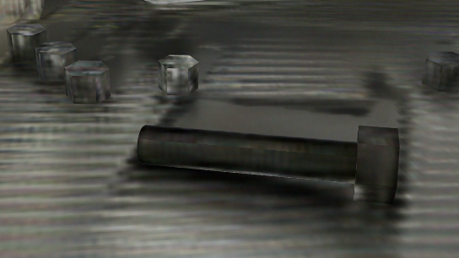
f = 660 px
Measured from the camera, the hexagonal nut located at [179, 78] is 22.0 centimeters away.
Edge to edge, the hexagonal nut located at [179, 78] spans 1.4 centimeters.
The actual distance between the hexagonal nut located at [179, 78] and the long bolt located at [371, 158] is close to 8.0 centimeters.
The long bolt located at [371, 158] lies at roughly 16.2 centimeters from the camera.
